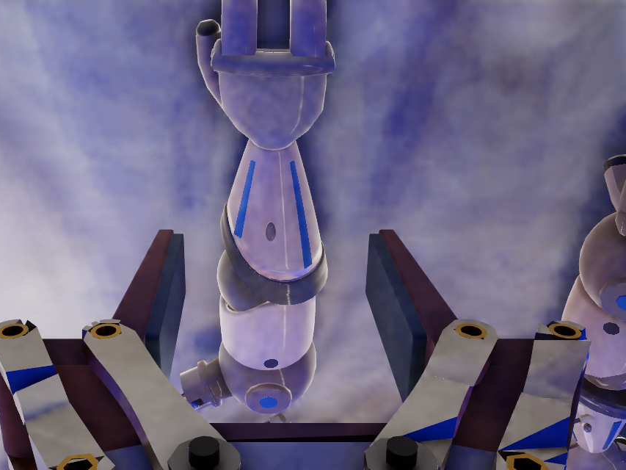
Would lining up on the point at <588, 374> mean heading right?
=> Yes.
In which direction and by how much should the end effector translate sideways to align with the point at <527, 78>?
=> My estimate is 7.0 cm right.
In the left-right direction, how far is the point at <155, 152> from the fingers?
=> 3.6 cm left, more or less.
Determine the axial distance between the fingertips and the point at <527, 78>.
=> Roughly 0.8 cm ahead of the tips.
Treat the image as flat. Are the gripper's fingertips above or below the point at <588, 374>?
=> In the image, the gripper's fingertips are above the point at <588, 374>.
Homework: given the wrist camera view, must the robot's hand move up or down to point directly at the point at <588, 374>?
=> It has to go down to point at the point at <588, 374>.
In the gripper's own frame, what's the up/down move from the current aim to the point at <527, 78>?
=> Roughly 5.2 cm up.
